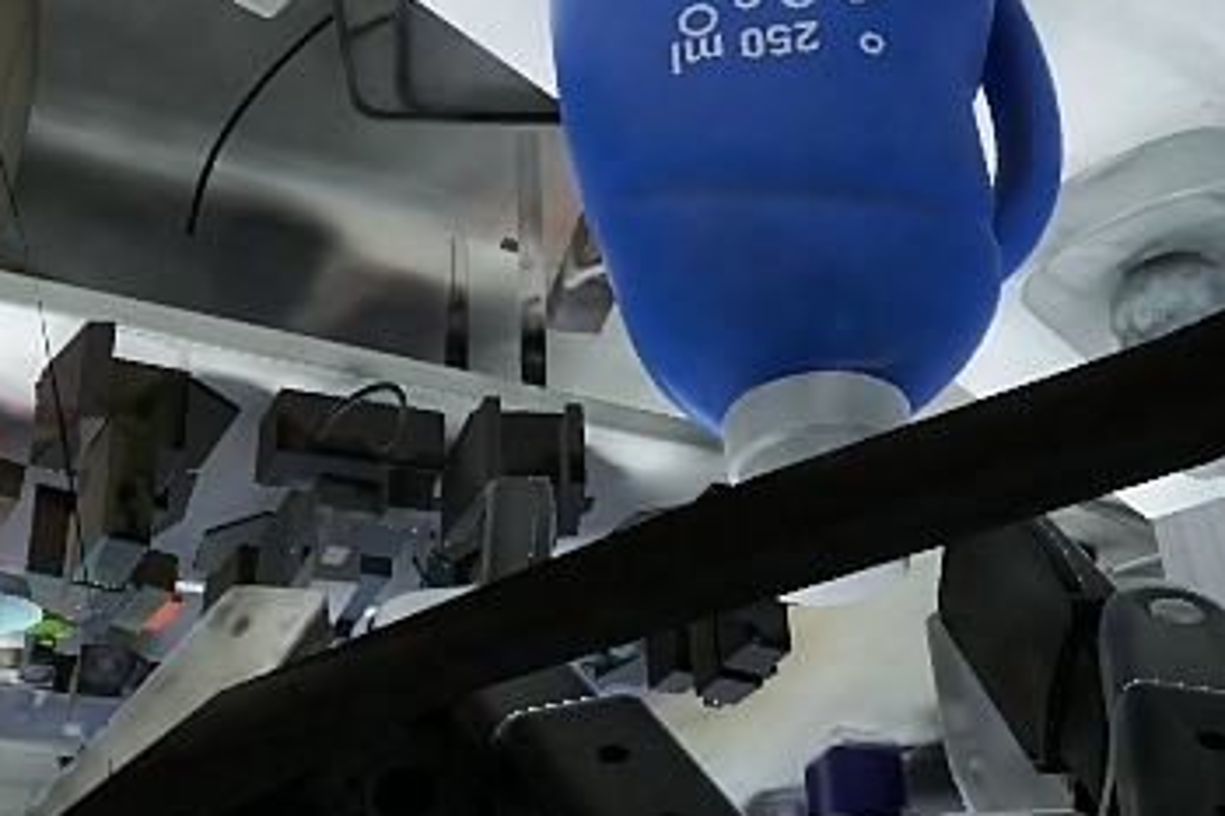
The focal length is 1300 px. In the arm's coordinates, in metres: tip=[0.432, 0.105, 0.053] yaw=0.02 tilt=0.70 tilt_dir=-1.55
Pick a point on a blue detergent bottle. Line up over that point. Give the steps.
Blue detergent bottle: pixel (799, 141)
Spot straight below the gripper: (737, 485)
Offset right in the image ~ 0.007 m
Offset up in the image ~ 0.024 m
Image right, in the arm's axes = (cos(yaw), sin(yaw)) = (cos(0.02), sin(0.02)) = (1.000, 0.020)
Image up, in the arm's axes = (-sin(yaw), cos(yaw)) = (-0.020, 1.000)
Move = offset right * image right + offset up * image up = 0.007 * (1.000, 0.020) + 0.024 * (-0.020, 1.000) = (0.007, 0.024) m
Target = tip + move = (0.432, 0.105) + (0.007, 0.024) = (0.439, 0.129) m
Distance to move = sqrt(0.007**2 + 0.024**2) = 0.025 m
Already lined up (within 0.02 m)? 0.025 >= 0.02, so no
